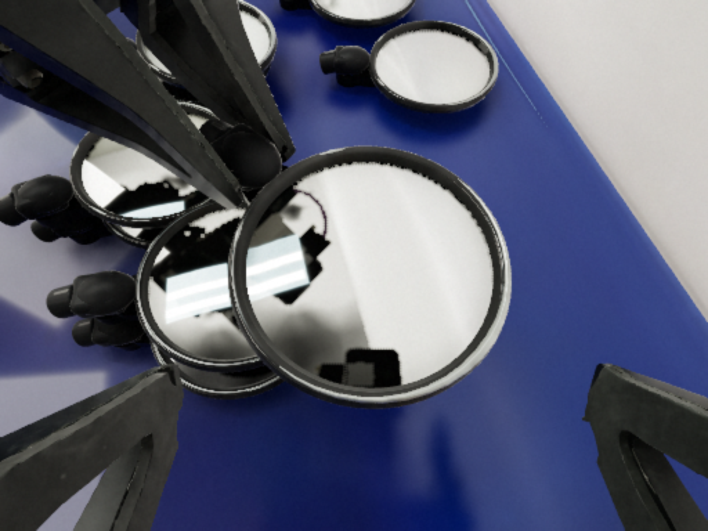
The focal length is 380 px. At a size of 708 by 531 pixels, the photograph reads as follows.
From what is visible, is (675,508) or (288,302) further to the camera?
(288,302)

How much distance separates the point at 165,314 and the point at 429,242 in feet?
0.357

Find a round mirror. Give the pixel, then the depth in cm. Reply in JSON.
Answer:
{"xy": [386, 320], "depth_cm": 10.0}

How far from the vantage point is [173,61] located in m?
0.125

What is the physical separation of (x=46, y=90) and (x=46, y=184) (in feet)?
0.231

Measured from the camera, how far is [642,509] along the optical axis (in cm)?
6.7

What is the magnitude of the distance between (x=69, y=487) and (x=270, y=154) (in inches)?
3.61

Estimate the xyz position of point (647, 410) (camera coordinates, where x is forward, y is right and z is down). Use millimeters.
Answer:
(66, 52, 25)

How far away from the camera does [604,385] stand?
0.253ft

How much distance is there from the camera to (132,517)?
0.215 ft

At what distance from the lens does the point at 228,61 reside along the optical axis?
0.336ft

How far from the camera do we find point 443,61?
0.235 metres

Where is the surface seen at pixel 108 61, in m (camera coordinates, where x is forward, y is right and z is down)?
(0.084, -0.055, -0.046)

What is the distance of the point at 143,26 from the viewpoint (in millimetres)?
124

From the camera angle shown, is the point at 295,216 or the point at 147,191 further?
the point at 147,191

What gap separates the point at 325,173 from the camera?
0.121m

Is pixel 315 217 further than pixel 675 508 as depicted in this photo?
Yes

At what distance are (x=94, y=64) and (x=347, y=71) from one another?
6.98 inches
